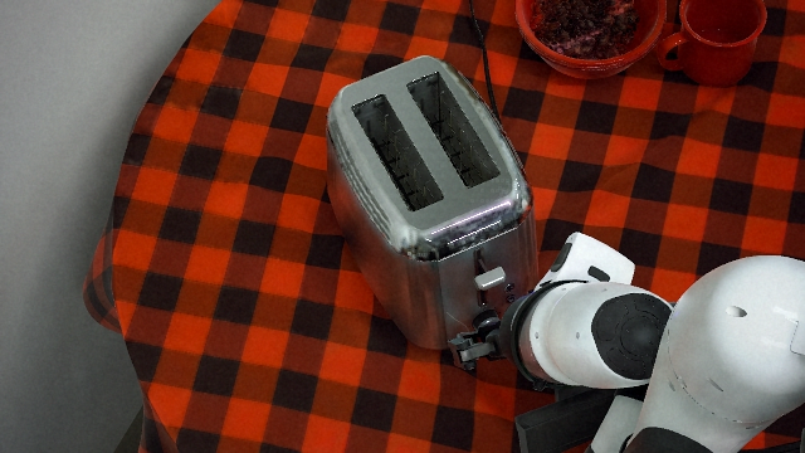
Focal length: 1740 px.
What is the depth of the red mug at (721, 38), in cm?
194.3
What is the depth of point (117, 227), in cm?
182.9
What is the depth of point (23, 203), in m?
1.90
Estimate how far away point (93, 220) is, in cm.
208.4
